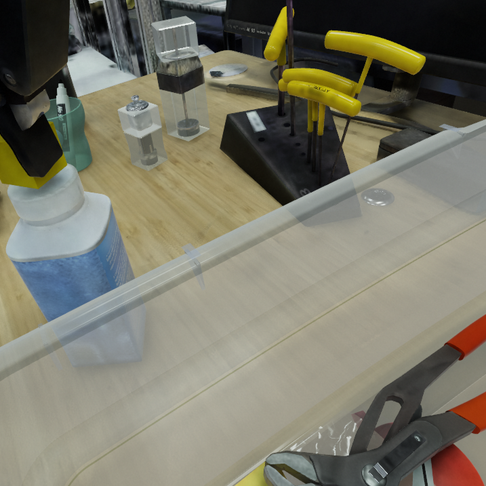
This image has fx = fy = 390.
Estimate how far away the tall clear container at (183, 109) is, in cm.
52.0
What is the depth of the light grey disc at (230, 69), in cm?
81.2
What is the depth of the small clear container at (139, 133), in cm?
47.8
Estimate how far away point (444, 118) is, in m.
0.515
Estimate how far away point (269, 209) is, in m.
0.415
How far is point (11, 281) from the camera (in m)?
0.381
